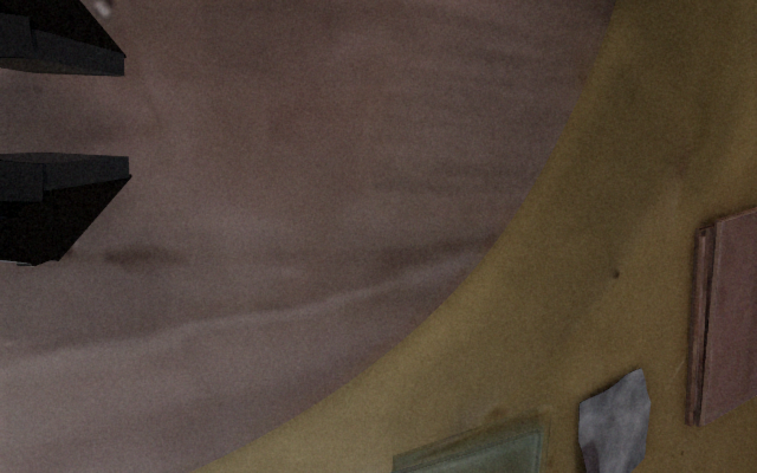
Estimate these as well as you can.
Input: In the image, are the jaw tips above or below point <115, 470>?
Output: above
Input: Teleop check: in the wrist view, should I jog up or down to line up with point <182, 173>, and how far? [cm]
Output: 2.2 down
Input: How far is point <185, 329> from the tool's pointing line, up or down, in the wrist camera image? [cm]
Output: 9.1 down
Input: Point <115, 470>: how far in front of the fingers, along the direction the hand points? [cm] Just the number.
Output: 5.9
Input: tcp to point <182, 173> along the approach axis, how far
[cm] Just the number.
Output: 7.5
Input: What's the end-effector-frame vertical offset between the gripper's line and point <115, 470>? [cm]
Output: 15.2 down
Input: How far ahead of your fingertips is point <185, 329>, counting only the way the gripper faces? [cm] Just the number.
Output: 7.5
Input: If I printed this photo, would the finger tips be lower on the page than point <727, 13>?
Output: yes
